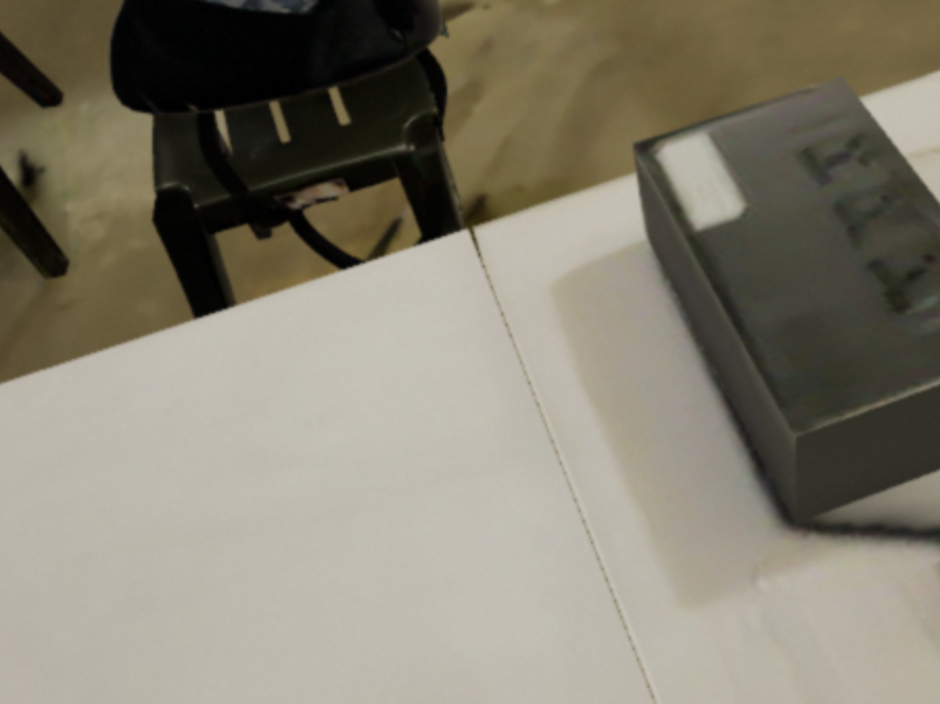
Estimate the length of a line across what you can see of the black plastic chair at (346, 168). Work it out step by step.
Actual size ≈ 24.7 cm
Edges: (247, 196), (442, 143)
Apparent size = √((442 - 247)² + (196 - 143)²) = 202 px
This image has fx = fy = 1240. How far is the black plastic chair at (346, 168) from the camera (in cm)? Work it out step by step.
Depth = focal length × actual size / apparent size = 1240 × 24.7 / 202 = 151.6 cm
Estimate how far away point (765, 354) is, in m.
0.705
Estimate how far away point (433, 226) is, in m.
1.556
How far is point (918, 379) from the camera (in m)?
0.677
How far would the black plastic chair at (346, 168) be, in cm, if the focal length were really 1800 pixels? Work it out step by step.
Depth = focal length × actual size / apparent size = 1800 × 24.7 / 202 = 220.1 cm
